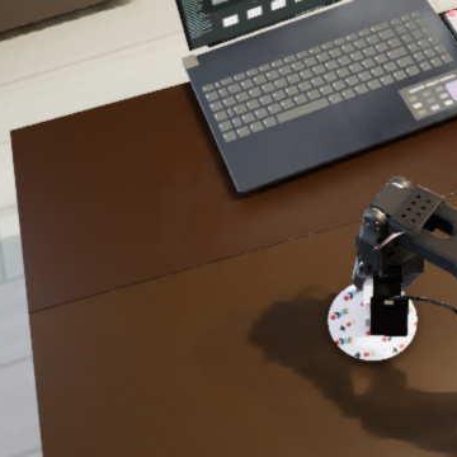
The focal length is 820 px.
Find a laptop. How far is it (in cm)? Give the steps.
Position in the image: (367, 53)
Opposite edges: (210, 126), (454, 37)
Span in pixels = √((454 − 210)² + (126 − 37)²) = 260 px
True span ≈ 35.8 cm
Depth = focal length × true span / span in pixels = 820 × 35.8 / 260 = 112.9 cm
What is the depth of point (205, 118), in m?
1.129
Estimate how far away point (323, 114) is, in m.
1.079
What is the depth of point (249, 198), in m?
1.046
